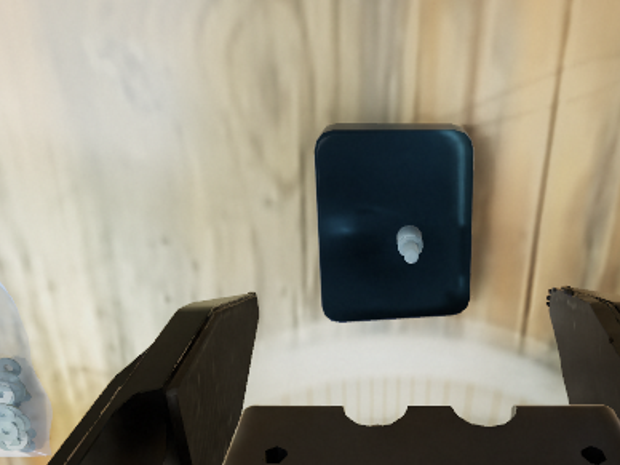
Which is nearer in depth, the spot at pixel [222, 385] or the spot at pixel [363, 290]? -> The spot at pixel [222, 385].
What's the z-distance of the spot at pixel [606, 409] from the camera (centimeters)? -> Maybe 4.6 centimetres.
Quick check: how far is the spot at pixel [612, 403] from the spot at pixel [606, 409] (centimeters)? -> roughly 4.4 centimetres
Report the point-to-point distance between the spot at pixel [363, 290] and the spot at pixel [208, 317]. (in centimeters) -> Around 7.5 centimetres, point to point.
